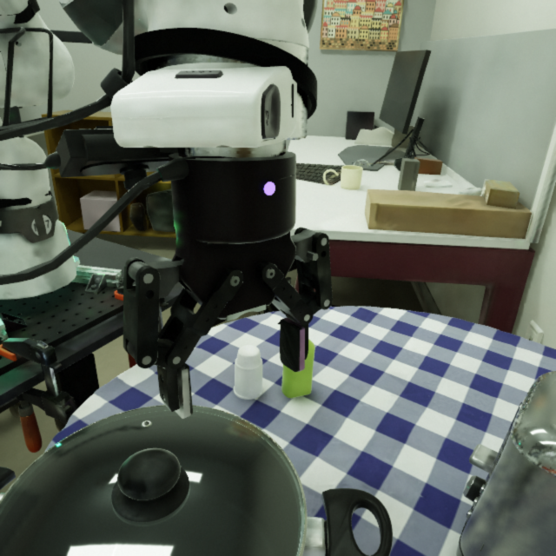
[request] please estimate depth for the small box at 507,190
(A) 4.4 ft
(B) 2.5 ft
(C) 7.7 ft
(D) 1.4 ft
[reply] (A)
[request] Determine whether the long cardboard box at 438,215 is located at a distance greater than 7.5 ft from the camera.
(A) Yes
(B) No
[reply] (B)
[request] Straight-line distance, the white bottle at 248,382 to the long cardboard box at 438,215?
(A) 1.5 ft
(B) 3.0 ft
(C) 0.7 ft
[reply] (B)
[request] What's the range from the camera to the computer screen at 411,101?
(A) 6.6 ft
(B) 13.2 ft
(C) 52.2 ft
(D) 26.2 ft
[reply] (A)
[request] Can you tell if the white bottle at 248,382 is closer to the camera than the grey box at 405,179?
(A) Yes
(B) No
[reply] (A)
